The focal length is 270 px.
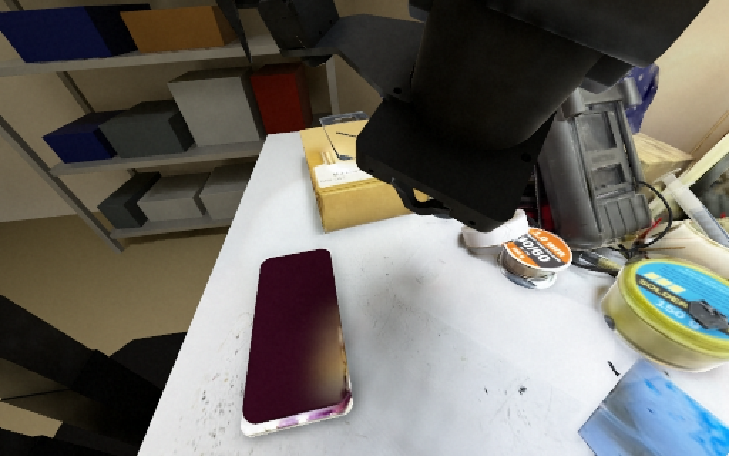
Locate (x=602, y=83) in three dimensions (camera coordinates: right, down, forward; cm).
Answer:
(6.8, -4.1, 7.5)

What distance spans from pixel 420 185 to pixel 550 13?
0.185 ft

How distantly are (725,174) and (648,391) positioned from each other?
205 mm

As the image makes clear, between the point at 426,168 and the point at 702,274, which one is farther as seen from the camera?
the point at 702,274

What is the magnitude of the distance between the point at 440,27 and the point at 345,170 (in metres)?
0.240

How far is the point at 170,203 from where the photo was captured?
4.291ft

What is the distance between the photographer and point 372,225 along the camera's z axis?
1.056 feet

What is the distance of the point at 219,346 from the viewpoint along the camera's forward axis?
0.717ft

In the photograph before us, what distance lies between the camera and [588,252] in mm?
257

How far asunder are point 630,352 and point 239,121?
4.246 feet

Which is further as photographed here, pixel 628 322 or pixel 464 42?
pixel 628 322

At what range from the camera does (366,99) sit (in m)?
1.420

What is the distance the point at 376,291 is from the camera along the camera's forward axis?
9.87 inches

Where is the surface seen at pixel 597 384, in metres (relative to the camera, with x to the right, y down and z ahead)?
(0.161, 0.108, 0.183)

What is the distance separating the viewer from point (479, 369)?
0.638 ft

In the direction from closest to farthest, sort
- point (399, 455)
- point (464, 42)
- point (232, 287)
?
1. point (464, 42)
2. point (399, 455)
3. point (232, 287)

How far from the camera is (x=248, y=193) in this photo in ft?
1.290
